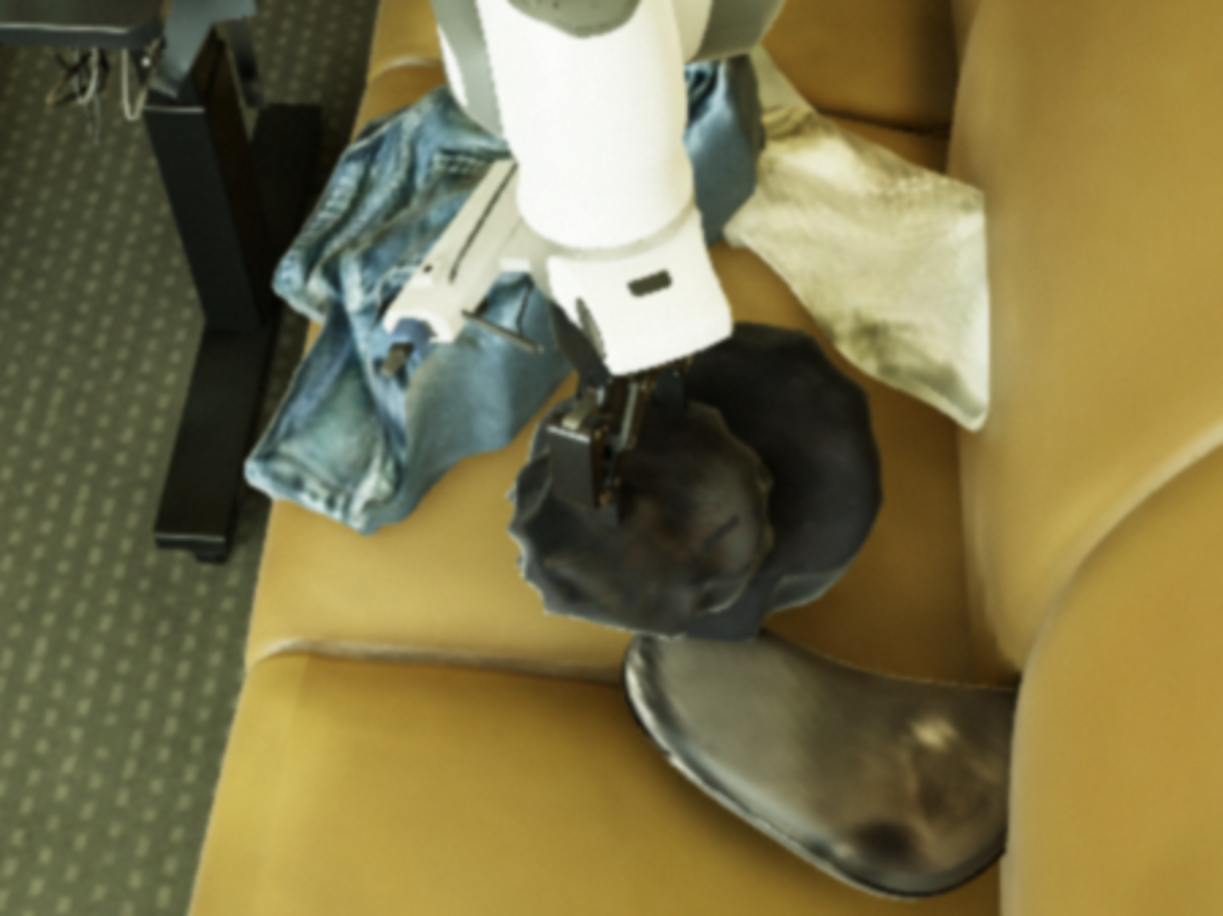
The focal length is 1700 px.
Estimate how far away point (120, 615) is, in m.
1.67
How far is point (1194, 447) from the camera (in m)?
0.90
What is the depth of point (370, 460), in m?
1.22
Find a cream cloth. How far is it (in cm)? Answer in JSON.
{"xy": [852, 256], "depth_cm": 125.4}
